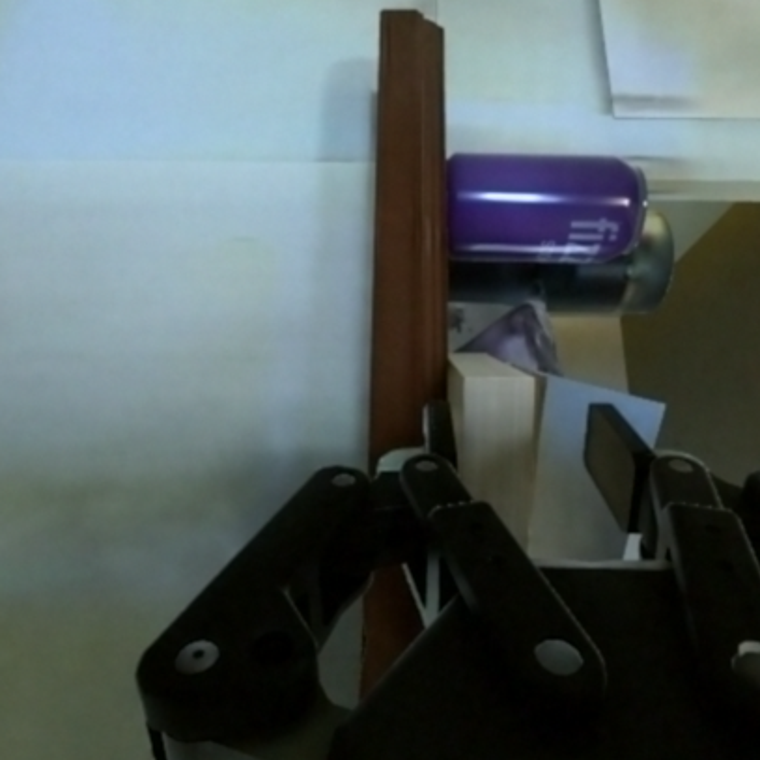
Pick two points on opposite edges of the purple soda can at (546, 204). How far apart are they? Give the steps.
Physical size: about 6.4 cm
Opposite edges: (545, 261), (547, 153)
Apparent size = sqrt((547 - 545)^2 + (261 - 153)^2) = 108 px
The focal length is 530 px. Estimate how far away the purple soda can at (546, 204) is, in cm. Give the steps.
Distance = focal length * physical size / apparent size = 530 * 6.4 / 108 = 31.4 cm
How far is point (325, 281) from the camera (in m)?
0.347
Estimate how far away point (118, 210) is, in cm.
36.3
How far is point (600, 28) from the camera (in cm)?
41.6
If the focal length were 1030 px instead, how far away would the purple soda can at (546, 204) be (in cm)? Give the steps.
Distance = focal length * physical size / apparent size = 1030 * 6.4 / 108 = 61.0 cm
